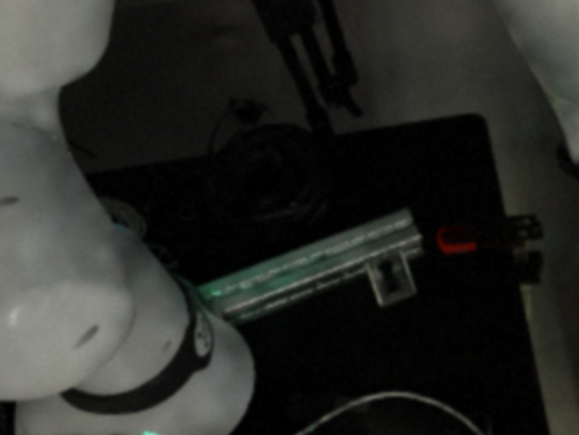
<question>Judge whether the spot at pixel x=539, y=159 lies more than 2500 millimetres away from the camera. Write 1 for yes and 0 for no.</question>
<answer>0</answer>
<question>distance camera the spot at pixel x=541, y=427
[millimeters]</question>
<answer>719 millimetres</answer>
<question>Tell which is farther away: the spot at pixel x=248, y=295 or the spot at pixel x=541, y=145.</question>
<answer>The spot at pixel x=541, y=145</answer>
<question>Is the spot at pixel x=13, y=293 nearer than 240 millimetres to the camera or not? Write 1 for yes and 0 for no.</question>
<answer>0</answer>
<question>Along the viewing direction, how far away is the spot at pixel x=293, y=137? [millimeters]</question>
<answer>909 millimetres</answer>
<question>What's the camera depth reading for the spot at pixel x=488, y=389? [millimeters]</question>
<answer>739 millimetres</answer>
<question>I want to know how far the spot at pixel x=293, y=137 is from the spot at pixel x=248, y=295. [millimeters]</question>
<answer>201 millimetres</answer>
